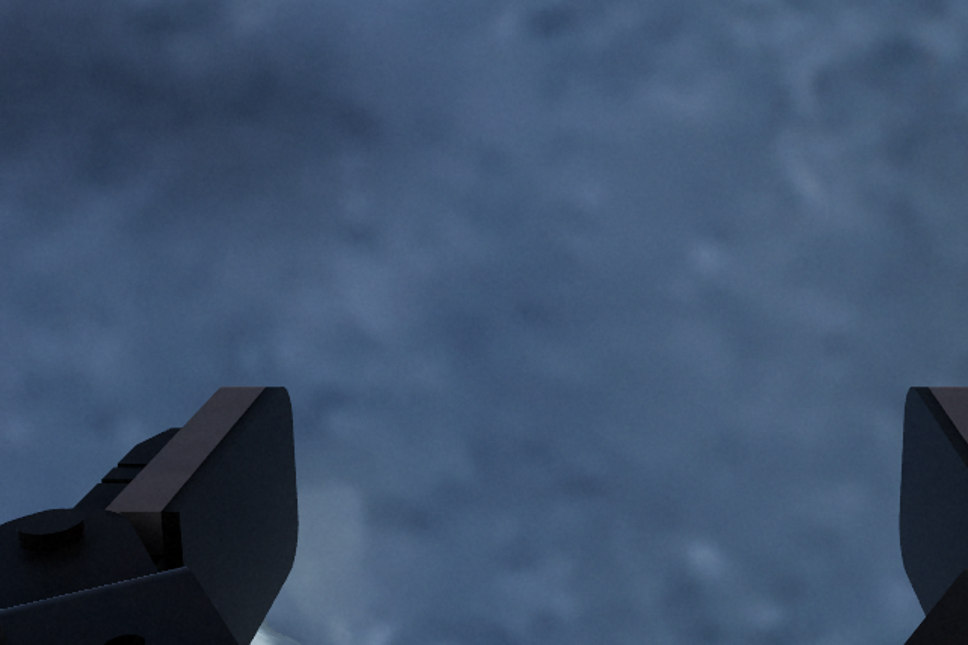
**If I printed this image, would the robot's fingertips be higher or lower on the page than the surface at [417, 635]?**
Higher

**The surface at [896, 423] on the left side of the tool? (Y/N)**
N

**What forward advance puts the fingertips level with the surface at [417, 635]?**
Roughly 127 millimeters

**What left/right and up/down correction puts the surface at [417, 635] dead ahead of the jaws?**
Left: 44 millimeters, down: 92 millimeters

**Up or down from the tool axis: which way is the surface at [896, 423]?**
Down

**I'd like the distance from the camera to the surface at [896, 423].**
Roughly 287 millimeters

